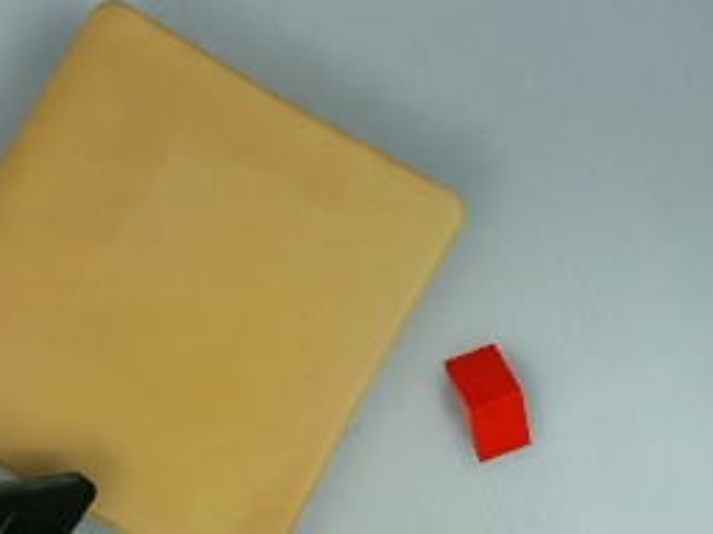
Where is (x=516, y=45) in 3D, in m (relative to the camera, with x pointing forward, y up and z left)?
(0.857, 0.102, -0.074)

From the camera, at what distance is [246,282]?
76.8 cm

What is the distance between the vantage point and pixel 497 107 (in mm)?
853

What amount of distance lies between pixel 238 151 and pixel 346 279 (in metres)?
0.070

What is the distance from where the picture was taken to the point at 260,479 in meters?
0.759

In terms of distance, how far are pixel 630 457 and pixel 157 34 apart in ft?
0.929

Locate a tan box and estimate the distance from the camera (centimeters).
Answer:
(171, 279), 76.5 centimeters

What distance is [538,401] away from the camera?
2.753 feet

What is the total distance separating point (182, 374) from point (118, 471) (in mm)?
47

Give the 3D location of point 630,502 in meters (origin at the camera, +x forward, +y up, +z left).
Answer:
(0.838, -0.107, -0.124)

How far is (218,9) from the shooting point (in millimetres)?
847

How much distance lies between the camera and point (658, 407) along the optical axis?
33.22 inches

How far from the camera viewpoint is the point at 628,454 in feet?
2.756

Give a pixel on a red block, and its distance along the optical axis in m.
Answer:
[486, 407], 0.812 m

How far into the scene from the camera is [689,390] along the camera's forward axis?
84.6 centimetres
